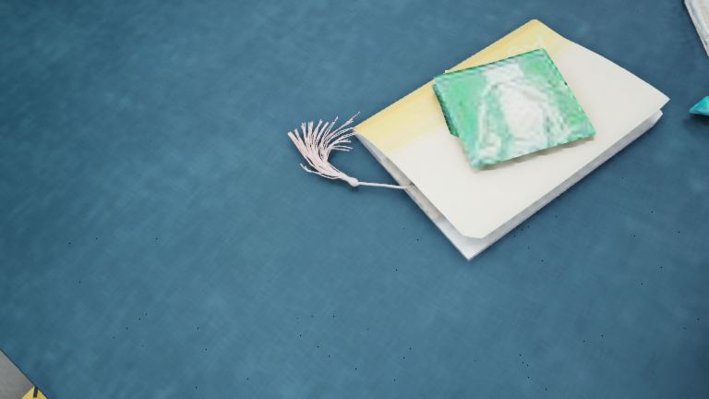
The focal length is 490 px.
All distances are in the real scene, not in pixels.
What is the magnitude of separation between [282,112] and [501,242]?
0.22m

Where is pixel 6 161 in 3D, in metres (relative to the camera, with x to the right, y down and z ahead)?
(-0.310, -0.034, 0.434)

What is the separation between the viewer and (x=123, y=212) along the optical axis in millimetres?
398

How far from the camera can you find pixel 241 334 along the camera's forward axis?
341 millimetres

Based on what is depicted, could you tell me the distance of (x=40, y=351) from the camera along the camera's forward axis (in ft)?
1.14

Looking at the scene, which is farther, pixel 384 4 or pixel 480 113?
pixel 384 4

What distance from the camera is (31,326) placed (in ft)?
1.17

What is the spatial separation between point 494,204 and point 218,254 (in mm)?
209

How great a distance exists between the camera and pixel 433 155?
1.243 ft

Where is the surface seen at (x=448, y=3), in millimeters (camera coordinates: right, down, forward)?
(94, -196, 488)

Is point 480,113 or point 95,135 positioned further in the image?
point 95,135

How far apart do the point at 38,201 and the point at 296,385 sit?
0.892 ft

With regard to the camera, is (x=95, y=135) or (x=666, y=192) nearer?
(x=666, y=192)

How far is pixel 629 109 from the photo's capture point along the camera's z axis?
0.38 meters

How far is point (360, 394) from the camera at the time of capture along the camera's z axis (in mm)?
316

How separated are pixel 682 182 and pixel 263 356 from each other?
0.34 meters

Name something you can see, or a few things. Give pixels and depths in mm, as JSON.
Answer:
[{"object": "green packet", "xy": [481, 97], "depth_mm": 386}]

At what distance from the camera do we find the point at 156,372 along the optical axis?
333 mm
